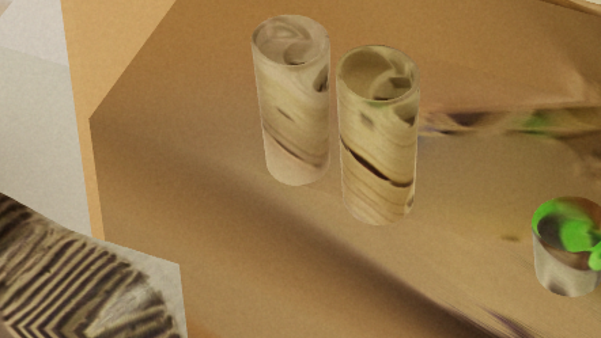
How far does the beige cylinder at pixel (303, 95) lie from the point of view of this shot? A rough figure will do. Don't use digits.
Three hundred three centimetres

Does the cup at pixel (586, 235) sit beyond the 230 centimetres mark from the camera? Write 1 for yes and 0 for no.
1

distance camera the yellowish-beige cylinder at pixel (373, 182)
A rough figure will do. Don't use digits.
Three hundred three centimetres

I want to know how far pixel (370, 167) is from the camera. A rough figure will do. Don't use digits.
Three hundred one centimetres

What's the depth to pixel (348, 99)? A rough figure will do. Don't use digits.
Two hundred ninety-six centimetres

